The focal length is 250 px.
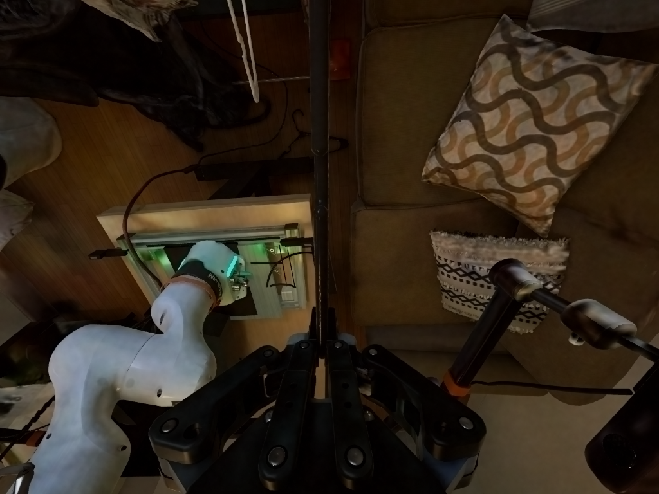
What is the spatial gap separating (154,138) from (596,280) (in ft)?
6.180

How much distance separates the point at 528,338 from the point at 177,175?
1.858 meters

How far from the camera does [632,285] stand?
66.0 centimetres

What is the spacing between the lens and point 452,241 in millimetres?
917

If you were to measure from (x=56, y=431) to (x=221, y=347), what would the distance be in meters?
0.448

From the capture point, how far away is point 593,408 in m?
1.288

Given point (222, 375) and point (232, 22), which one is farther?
point (232, 22)

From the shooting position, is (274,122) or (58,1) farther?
(274,122)

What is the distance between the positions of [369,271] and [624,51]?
100.4cm

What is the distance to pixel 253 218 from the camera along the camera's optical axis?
2.339 ft

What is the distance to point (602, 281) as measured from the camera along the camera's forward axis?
28.06 inches

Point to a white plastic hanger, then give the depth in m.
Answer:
[257,96], 0.615 m

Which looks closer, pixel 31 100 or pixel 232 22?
pixel 232 22

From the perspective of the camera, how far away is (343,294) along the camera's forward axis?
183.1 cm

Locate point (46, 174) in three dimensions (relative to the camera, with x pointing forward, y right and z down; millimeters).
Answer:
(1358, -1555, -398)

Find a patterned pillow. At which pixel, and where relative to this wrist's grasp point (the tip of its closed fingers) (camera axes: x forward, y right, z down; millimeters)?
(516, 141), offset (497, 518, -344)

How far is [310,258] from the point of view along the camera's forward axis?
30.93 inches

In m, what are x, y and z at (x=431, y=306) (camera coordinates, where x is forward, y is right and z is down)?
(1.277, 0.527, 0.308)

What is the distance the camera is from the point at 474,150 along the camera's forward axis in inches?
28.80
